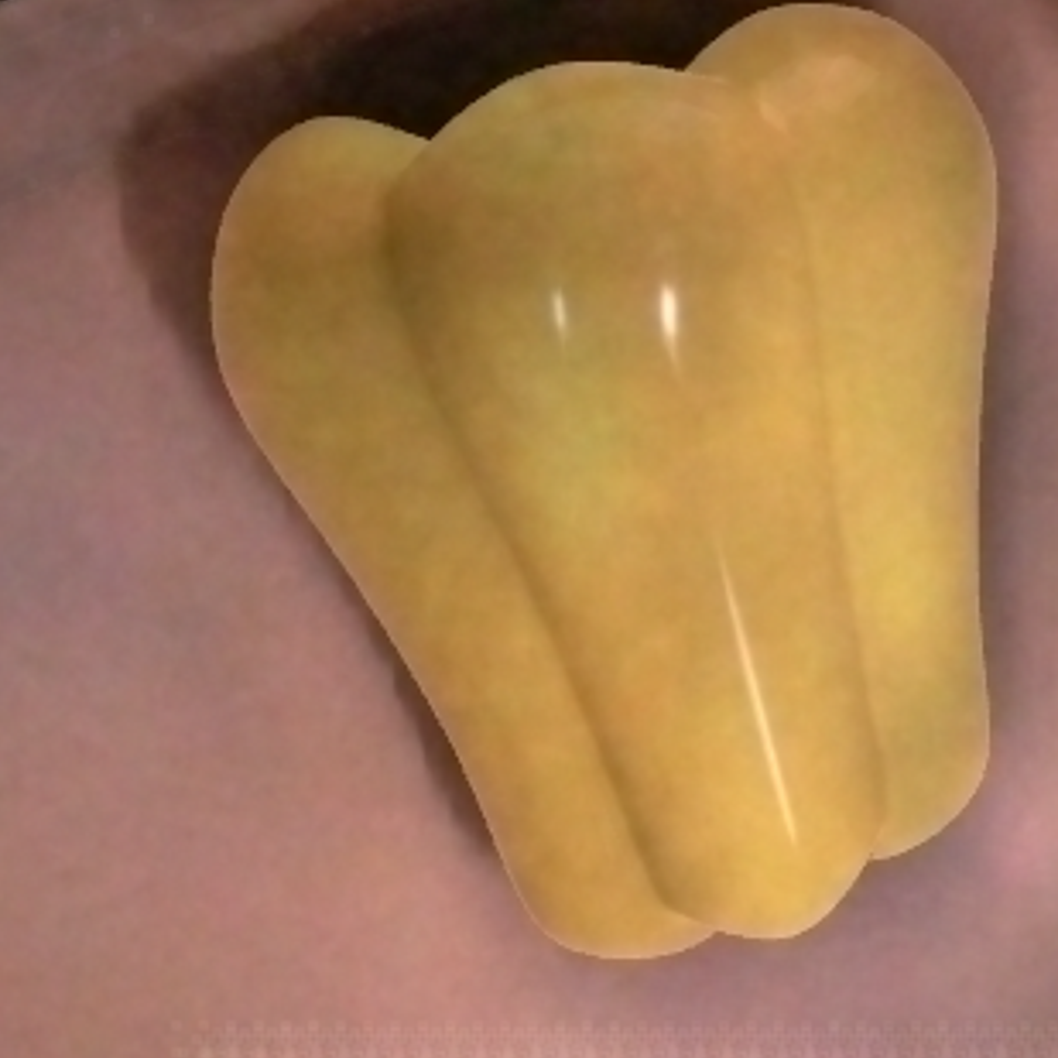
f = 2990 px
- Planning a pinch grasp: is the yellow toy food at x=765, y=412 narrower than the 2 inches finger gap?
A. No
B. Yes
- B. Yes
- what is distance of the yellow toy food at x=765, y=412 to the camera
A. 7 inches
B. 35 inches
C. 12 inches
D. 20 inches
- A. 7 inches
